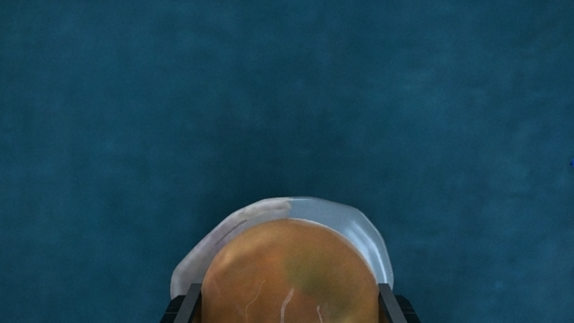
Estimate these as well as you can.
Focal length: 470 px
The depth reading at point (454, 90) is 23.2 cm.
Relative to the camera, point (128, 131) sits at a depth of 23.6 cm.
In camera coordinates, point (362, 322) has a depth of 17.6 cm.
